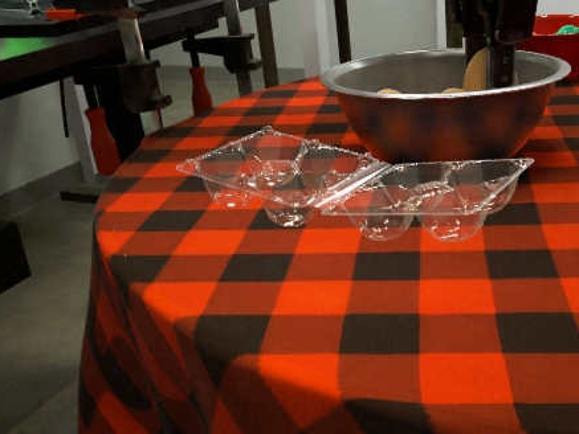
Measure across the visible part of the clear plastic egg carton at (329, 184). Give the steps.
Actual size ≈ 22.4 cm
Opposite edges: (179, 165), (504, 206)
Size in pixels = √((504 − 179)² + (206 − 165)²) = 328 px
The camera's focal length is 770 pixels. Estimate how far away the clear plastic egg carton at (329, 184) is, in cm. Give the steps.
Depth = focal length × actual size / size in pixels = 770 × 22.4 / 328 = 52.6 cm
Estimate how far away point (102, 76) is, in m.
0.80
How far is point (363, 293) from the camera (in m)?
0.44
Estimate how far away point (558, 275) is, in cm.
44.1
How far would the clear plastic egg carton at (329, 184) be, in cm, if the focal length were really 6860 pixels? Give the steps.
Depth = focal length × actual size / size in pixels = 6860 × 22.4 / 328 = 468.5 cm
